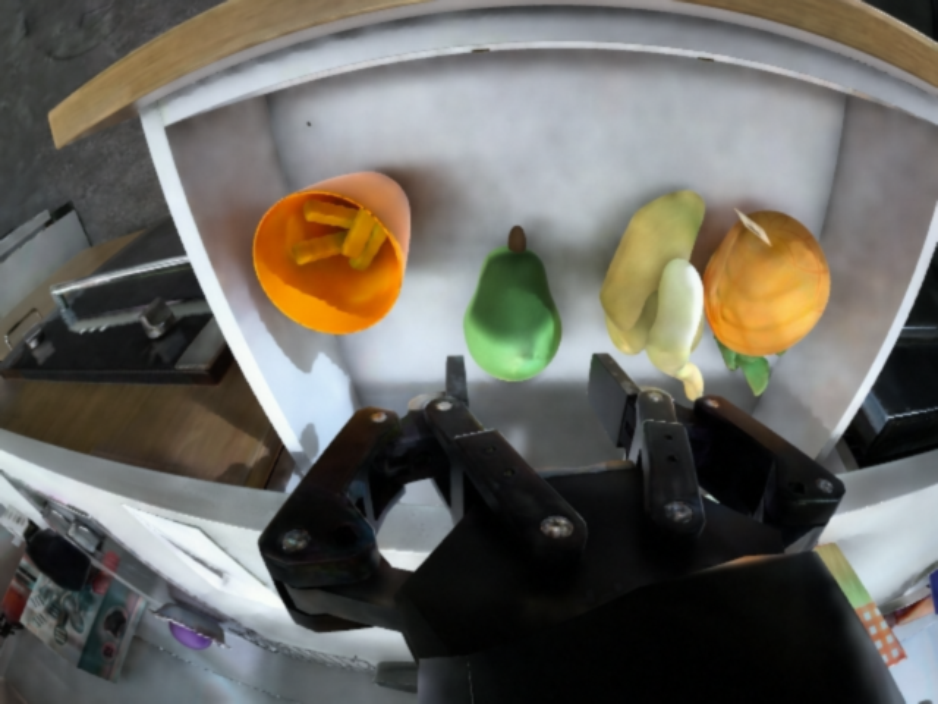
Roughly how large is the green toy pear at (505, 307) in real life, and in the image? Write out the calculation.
True size ≈ 7.4 cm
Opposite edges: (489, 253), (528, 378)
Size in the image = √((528 − 489)² + (378 − 253)²) = 131 px
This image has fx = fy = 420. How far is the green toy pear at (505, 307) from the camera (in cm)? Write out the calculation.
Depth = focal length × true size / size in the image = 420 × 7.4 / 131 = 23.7 cm
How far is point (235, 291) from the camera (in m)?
0.194
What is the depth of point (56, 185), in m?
0.907
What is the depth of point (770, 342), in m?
0.194
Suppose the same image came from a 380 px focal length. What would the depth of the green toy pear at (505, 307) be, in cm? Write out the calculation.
Depth = focal length × true size / size in the image = 380 × 7.4 / 131 = 21.5 cm
